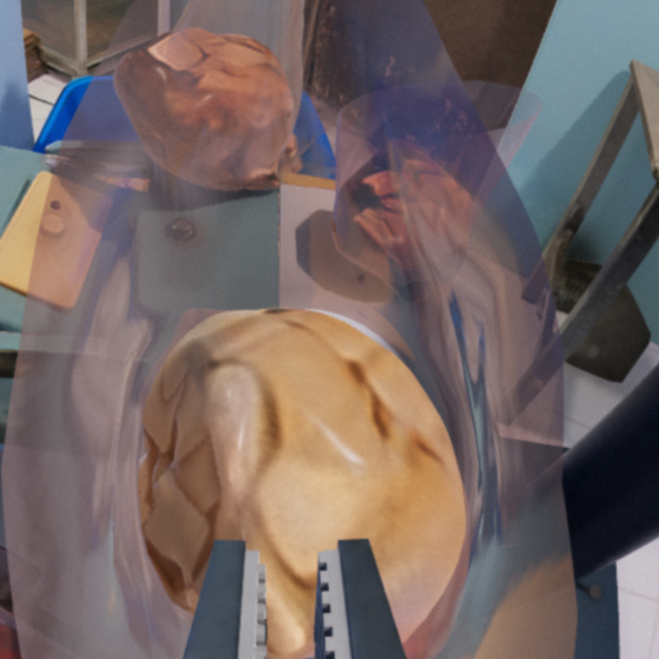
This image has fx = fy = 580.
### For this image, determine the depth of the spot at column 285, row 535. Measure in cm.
14.5 cm

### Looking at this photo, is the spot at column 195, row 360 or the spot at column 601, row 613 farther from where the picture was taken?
The spot at column 601, row 613

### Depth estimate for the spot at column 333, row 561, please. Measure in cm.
8.2 cm

